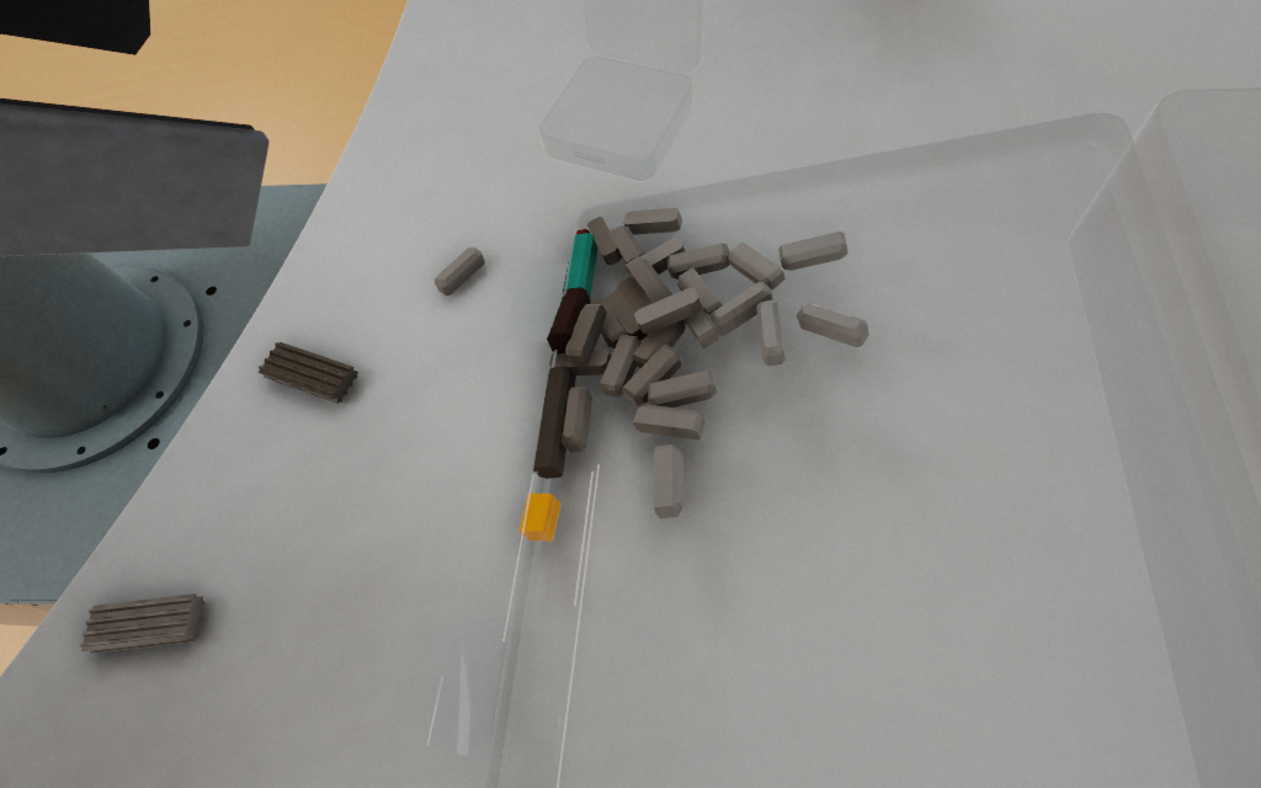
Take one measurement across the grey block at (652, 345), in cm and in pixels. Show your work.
Actual size ≈ 2.1 cm
Edges: (633, 358), (685, 324)
Apparent size = sqrt((685 - 633)^2 + (358 - 324)^2) = 62 px
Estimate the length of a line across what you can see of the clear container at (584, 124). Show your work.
Actual size ≈ 5.6 cm
Edges: (556, 100), (678, 132)
Apparent size = sqrt((678 - 556)^2 + (132 - 100)^2) = 126 px
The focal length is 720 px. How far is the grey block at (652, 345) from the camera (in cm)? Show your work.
Distance = focal length * actual size / apparent size = 720 * 2.1 / 62 = 24.4 cm
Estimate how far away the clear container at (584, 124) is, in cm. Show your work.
Distance = focal length * actual size / apparent size = 720 * 5.6 / 126 = 32.0 cm
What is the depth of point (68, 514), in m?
0.693
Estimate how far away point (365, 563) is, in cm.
23.5
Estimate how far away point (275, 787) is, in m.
0.206
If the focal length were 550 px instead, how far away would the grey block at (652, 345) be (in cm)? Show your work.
Distance = focal length * actual size / apparent size = 550 * 2.1 / 62 = 18.6 cm
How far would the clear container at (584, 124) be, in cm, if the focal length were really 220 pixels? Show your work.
Distance = focal length * actual size / apparent size = 220 * 5.6 / 126 = 9.8 cm
